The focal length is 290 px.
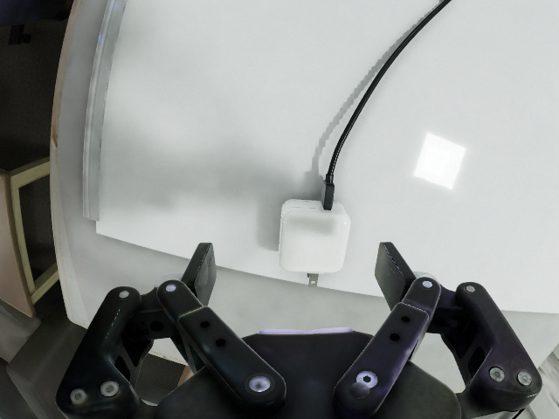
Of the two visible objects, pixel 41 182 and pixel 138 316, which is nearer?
pixel 138 316

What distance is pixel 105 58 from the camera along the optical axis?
16.0 cm

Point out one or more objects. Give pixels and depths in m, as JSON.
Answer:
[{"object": "white power adapter", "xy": [311, 241], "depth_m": 0.183}, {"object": "black cable", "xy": [389, 60], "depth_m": 0.159}]

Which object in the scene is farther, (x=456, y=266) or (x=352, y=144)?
(x=456, y=266)

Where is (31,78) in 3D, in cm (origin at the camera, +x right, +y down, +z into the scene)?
(-107.5, -56.5, 82.5)

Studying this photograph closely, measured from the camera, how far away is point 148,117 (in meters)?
0.179

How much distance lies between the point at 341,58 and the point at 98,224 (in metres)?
0.227

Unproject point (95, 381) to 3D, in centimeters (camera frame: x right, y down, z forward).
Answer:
(-5.0, 4.7, 5.8)

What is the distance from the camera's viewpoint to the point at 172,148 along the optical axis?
188 millimetres

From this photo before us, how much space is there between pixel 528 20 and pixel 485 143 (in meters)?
0.127

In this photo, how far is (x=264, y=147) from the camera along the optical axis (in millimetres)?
189

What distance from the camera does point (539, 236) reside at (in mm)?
213

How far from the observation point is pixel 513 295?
0.787ft

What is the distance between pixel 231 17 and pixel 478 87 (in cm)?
18.4

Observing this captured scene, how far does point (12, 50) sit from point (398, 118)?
1.576 m

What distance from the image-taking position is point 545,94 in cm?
16.3

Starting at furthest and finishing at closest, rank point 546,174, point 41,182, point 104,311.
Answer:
point 41,182 → point 546,174 → point 104,311

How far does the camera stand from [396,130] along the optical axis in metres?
0.183
